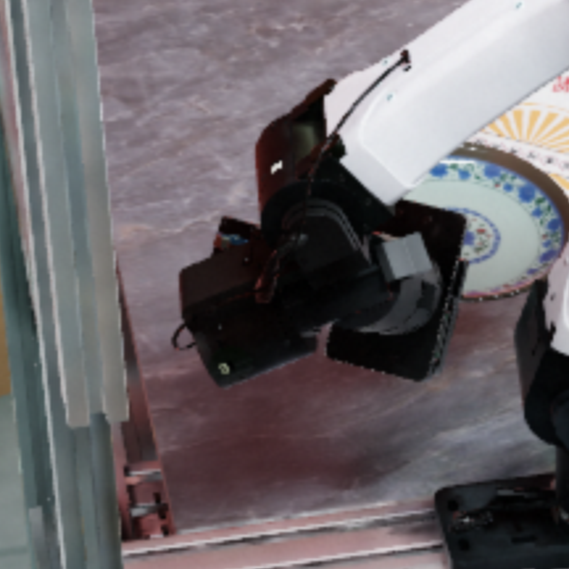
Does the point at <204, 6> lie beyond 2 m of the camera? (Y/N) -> Y
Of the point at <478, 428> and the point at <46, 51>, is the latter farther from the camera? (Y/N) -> N
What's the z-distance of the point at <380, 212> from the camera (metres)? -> 2.40 m or so.
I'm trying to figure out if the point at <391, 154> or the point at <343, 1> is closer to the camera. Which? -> The point at <391, 154> is closer.
